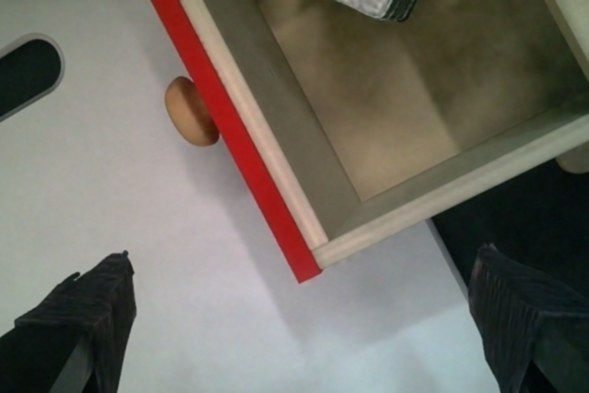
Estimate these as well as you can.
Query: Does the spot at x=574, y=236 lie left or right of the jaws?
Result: right
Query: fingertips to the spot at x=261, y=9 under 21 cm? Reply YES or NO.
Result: YES
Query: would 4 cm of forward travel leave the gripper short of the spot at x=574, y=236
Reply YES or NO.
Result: YES
